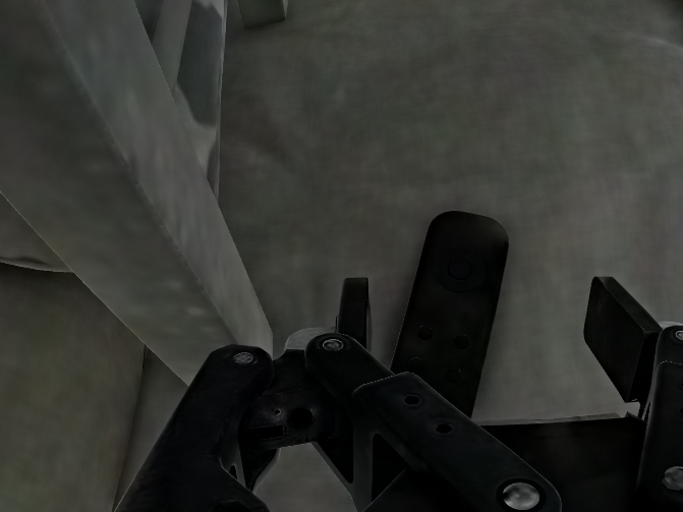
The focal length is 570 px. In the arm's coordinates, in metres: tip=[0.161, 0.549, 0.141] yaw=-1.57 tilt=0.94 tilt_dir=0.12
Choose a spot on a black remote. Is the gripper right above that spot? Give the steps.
Black remote: at (425, 345)
Spot straight below the gripper: (475, 351)
Offset right in the image ≈ -0.019 m
Offset up in the image ≈ 0.004 m
Image right, in the arm's axes = (cos(yaw), sin(yaw)) = (cos(-1.57), sin(-1.57)) = (0.001, -1.000)
Image up, in the arm's axes = (-sin(yaw), cos(yaw)) = (1.000, 0.001)
Move = offset right × image right + offset up × image up = -0.019 × (0.001, -1.000) + 0.004 × (1.000, 0.001) = (0.004, 0.019) m
Target = tip + move = (0.161, 0.549) + (0.004, 0.019) = (0.165, 0.568) m
Distance to move = √(0.004² + 0.019²) = 0.019 m
Lined up (within 0.02 m)? 0.019 < 0.02, so yes
